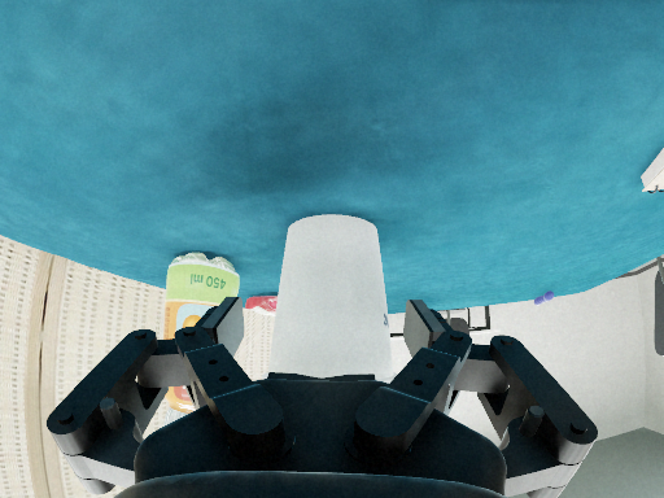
Q: Is the spot at pixel (362, 249) nearer than 8 centimeters to the camera or not? Return a boolean.
A: false
Q: Camera distance of the spot at pixel (368, 375)?
A: about 8.6 centimeters
Q: For this image, determine the depth of the spot at pixel (424, 332).
A: about 11.7 centimeters
